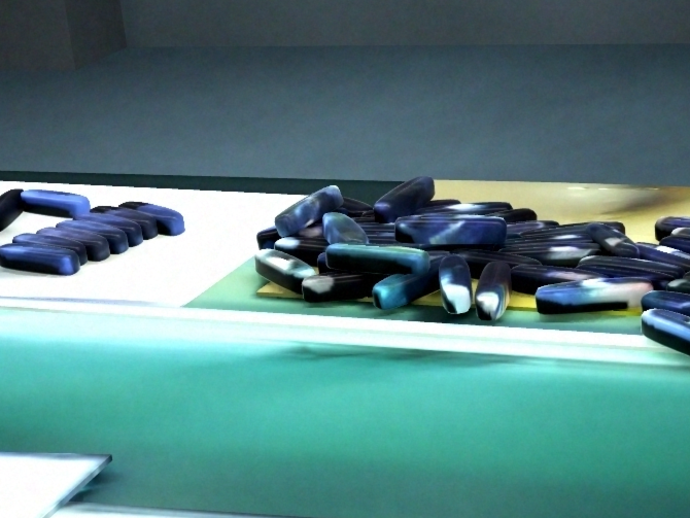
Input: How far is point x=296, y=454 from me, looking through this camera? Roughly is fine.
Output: about 1.7 m
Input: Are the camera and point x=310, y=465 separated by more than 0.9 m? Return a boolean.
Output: true
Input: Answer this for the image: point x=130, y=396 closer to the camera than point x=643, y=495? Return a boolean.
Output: false
